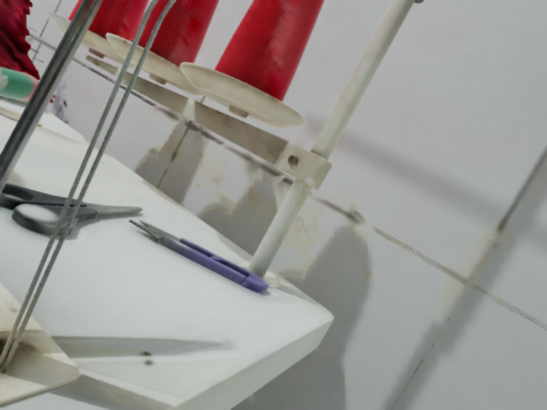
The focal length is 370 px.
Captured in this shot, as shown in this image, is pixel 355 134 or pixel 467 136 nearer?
pixel 467 136

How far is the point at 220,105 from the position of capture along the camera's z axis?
56.0cm

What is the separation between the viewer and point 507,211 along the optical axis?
1.301ft

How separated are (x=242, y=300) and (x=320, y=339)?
97 millimetres

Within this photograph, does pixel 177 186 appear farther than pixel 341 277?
Yes

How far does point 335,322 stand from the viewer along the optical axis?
1.488 feet

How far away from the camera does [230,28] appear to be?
0.57 metres

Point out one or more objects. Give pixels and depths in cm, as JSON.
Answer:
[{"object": "cream thread stand", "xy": [316, 163], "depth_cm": 28.8}, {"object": "purple thread clippers", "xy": [167, 241], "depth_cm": 26.6}]

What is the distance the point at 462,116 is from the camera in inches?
16.74

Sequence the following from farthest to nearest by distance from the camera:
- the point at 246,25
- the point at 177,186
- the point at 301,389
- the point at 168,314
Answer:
the point at 177,186, the point at 301,389, the point at 246,25, the point at 168,314

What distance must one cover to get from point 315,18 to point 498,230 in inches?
11.53

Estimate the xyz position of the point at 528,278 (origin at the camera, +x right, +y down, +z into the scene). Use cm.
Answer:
(26.7, 7.7, 38.2)

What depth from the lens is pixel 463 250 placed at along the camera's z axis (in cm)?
40.8

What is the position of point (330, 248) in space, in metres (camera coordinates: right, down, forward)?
(0.073, 0.056, 0.467)

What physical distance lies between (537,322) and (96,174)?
0.47 metres

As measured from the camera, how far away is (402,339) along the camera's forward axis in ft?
1.38

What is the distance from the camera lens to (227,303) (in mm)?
230

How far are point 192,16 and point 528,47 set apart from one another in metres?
0.37
